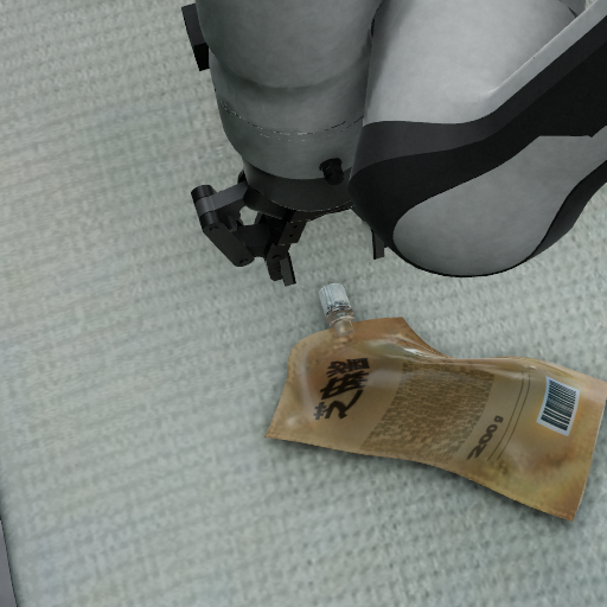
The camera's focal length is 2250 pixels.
Prompt: What's the length of the vector from the point at (447, 390) to the brown spouted pouch at pixel (352, 396)?
A) 9cm
B) 3cm
C) 5cm
D) 14cm
Response: C

Prompt: What's the 3D distance the point at (536, 486) to the point at (63, 50)?
A) 42cm
B) 15cm
C) 72cm
D) 25cm
Response: A

Prompt: What's the z-distance of the brown spouted pouch at pixel (352, 396) from the camera?
A) 130cm
B) 59cm
C) 87cm
D) 192cm
Response: A

Prompt: What's the camera depth reading for the point at (563, 292)?
A) 28cm
B) 134cm
C) 62cm
Response: B

Prompt: In this picture, how far from the camera is the point at (536, 486)?
A) 127cm
B) 593cm
C) 1283cm
D) 274cm
Response: A

Prompt: How far away does the point at (51, 136) sit from the point where this was shot?
A) 284cm
B) 200cm
C) 141cm
D) 404cm
Response: C

Prompt: How much distance separates the camera from the point at (63, 50)?
A) 144cm
B) 101cm
Response: A

